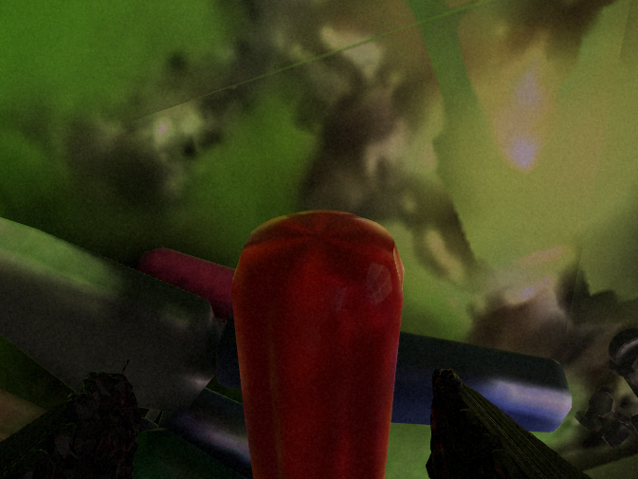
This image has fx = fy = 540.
For this image, determine the depth of the red handled screwdriver @ x=329, y=328. I need it in cm. Spell it out.

nine centimetres

For this image, determine the depth of point x=624, y=243. I need it in cm. Spell it out.

sixteen centimetres

For this image, determine the depth of point x=355, y=227. I need it in cm. Spell it out.

ten centimetres

For this image, determine the depth of point x=395, y=356. I need it in cm. Spell it out.

ten centimetres

For this image, determine the depth of point x=311, y=37. I need it in cm. Spell it out.

thirteen centimetres

